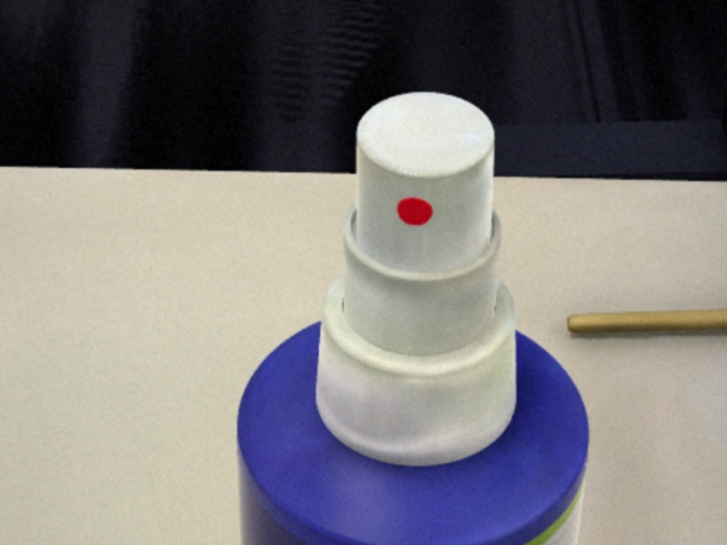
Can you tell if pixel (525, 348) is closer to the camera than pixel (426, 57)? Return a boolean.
true
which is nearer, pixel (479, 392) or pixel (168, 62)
pixel (479, 392)
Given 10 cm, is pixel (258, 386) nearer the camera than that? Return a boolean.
false
